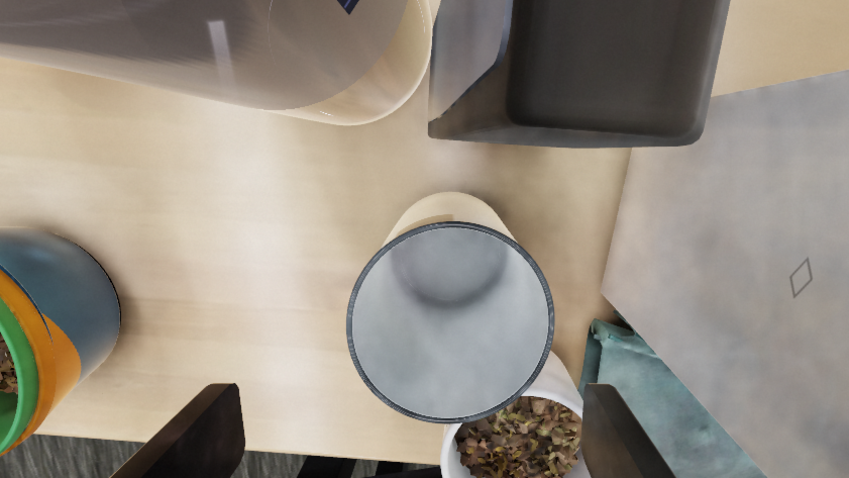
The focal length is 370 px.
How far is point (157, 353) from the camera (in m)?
0.233
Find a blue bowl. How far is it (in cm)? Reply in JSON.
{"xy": [35, 253], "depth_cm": 19.0}
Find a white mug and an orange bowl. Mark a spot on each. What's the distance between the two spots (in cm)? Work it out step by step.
White mug: at (415, 319), depth ~ 19.5 cm
Orange bowl: at (65, 357), depth ~ 18.5 cm
Offset in the image plane ~ 17.5 cm
Depth offset = 19.5 - 18.5 = 1.0 cm
Straight-line distance = sqrt(offset in the image plane**2 + depth offset**2) = sqrt(17.5**2 + 1.0**2) = 17.5 cm
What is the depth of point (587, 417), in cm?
9.0
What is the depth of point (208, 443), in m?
0.080
